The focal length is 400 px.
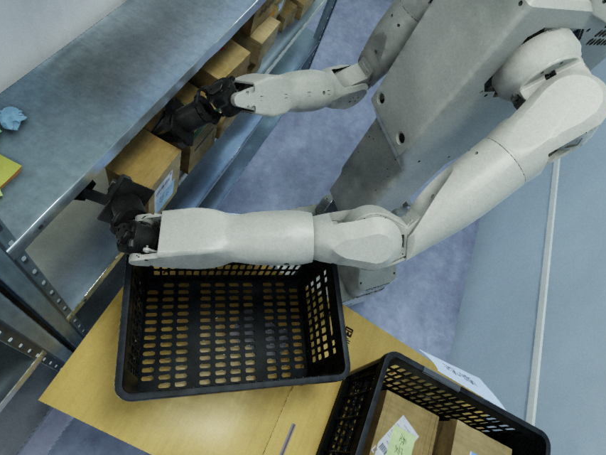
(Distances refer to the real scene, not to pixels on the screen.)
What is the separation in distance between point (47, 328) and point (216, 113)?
0.599m

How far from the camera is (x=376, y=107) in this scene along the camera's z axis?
100.7 centimetres

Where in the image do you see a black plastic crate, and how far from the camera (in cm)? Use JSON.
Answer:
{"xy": [133, 316], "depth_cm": 88.0}

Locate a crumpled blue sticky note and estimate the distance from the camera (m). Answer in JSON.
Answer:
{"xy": [9, 119], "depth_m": 0.630}

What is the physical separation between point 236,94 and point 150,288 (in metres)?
0.561

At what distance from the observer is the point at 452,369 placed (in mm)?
1052

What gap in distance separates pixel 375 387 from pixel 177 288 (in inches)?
22.69

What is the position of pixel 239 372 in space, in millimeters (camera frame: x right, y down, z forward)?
(-167, 385, 1078)

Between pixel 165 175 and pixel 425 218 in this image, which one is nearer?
pixel 425 218

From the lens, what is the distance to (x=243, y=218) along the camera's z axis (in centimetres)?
73.6

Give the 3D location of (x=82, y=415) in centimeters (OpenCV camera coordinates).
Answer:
(-50.3, 43.0, 94.1)

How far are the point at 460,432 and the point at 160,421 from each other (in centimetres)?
74.5

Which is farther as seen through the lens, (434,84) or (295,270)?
(295,270)

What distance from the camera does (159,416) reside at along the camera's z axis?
98.3 centimetres

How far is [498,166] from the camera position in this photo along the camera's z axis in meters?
0.695

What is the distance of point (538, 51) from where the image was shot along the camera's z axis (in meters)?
0.688

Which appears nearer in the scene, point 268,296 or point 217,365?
point 217,365

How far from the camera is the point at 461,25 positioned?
731 millimetres

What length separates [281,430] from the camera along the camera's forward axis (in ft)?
3.429
